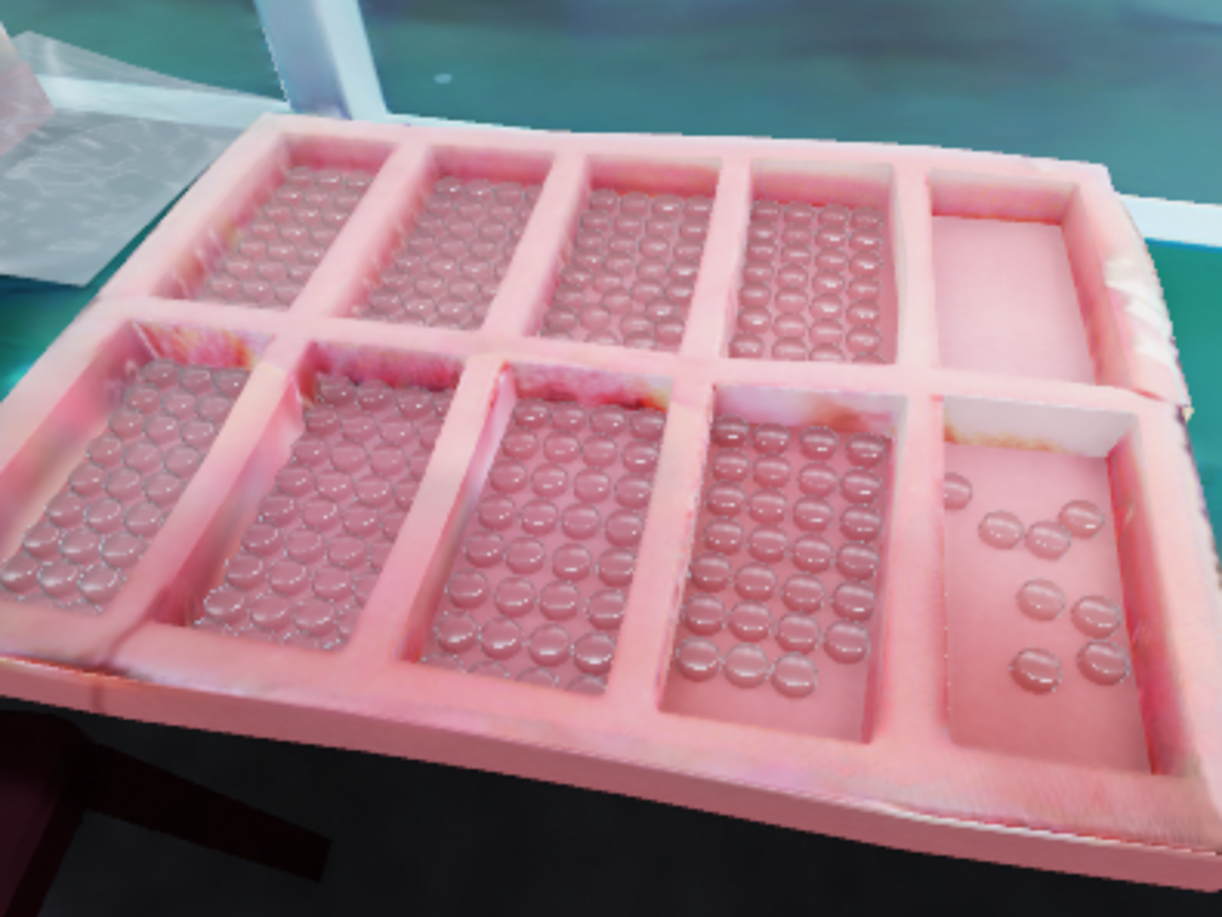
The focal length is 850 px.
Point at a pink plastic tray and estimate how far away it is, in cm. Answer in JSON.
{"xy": [448, 498], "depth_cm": 28.6}
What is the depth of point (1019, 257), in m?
0.379
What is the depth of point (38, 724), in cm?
64.0
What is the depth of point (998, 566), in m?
0.285
